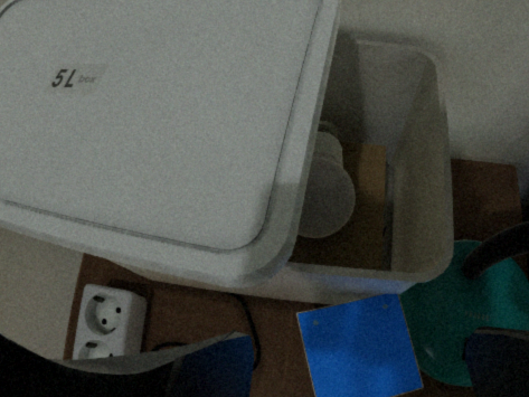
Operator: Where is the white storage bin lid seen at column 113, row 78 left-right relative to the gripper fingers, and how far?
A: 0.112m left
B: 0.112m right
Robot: A
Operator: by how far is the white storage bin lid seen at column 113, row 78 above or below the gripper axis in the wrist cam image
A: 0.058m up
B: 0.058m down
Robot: A
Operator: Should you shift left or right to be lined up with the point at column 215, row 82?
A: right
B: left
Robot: B
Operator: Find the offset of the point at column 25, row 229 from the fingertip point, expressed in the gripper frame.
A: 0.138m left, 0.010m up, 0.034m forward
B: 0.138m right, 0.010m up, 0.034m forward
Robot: A
